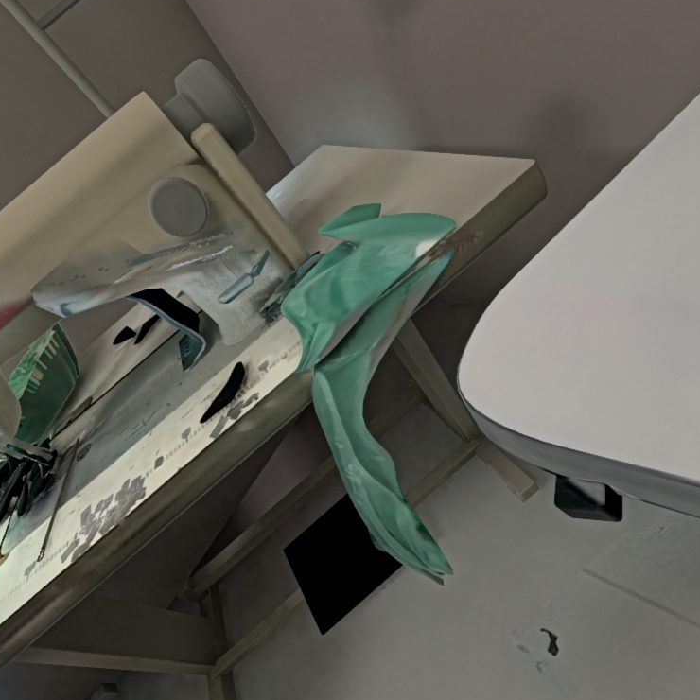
Q: In this image, which is closer: the green plastic bag at (353, 337) or the spot at pixel (236, 656)? Reply in plain English.
A: Between the green plastic bag at (353, 337) and the spot at pixel (236, 656), the one that comes first in depth is the green plastic bag at (353, 337).
Q: How far is the spot at pixel (388, 455) from where the picture was taken? Reply in plain English.
A: From where the picture was taken, the spot at pixel (388, 455) is about 0.315 m away.
Q: Checking: how far is the spot at pixel (388, 455) from the green plastic bag at (353, 337)? Reply in plain English.
A: The estimated distance from the green plastic bag at (353, 337) to the spot at pixel (388, 455) is 0.107 m.
